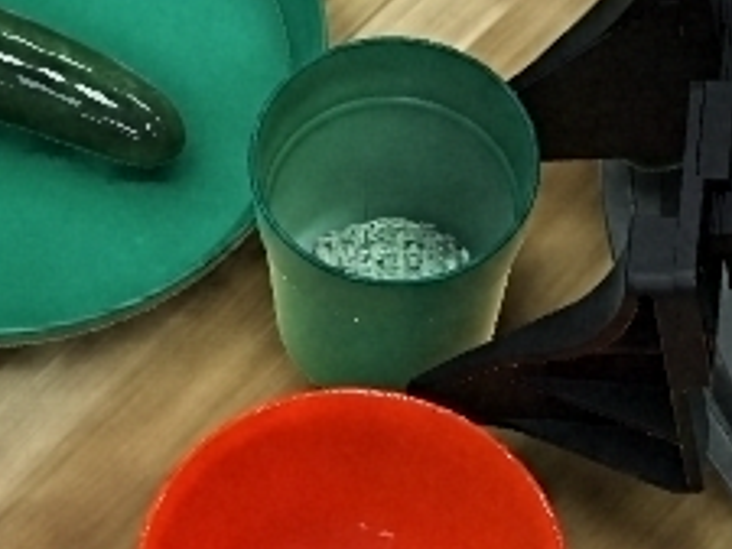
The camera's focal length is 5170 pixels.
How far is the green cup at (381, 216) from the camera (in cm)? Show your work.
Real size ~ 6.9 cm
Edges: (257, 216), (530, 216)
Apparent size = 530 - 257 = 273 px
Depth = focal length * real size / apparent size = 5170 * 6.9 / 273 = 130.7 cm
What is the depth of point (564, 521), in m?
1.369
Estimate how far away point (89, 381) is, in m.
1.388
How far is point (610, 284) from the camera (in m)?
1.269
